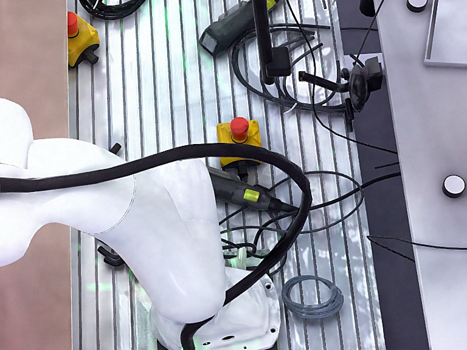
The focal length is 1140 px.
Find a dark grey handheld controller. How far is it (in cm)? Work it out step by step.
Location: (228, 32)
Opposite edges: (219, 15), (239, 37)
Span in pixels = √((239 − 219)² + (37 − 15)²) = 30 px
Physical span ≈ 5.8 cm
Distance = focal length × physical span / span in pixels = 1140 × 5.8 / 30 = 220.4 cm
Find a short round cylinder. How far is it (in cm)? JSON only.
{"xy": [455, 187], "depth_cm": 194.3}
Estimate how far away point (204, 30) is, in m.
2.225
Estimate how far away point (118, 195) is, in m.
1.452
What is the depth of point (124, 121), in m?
2.173
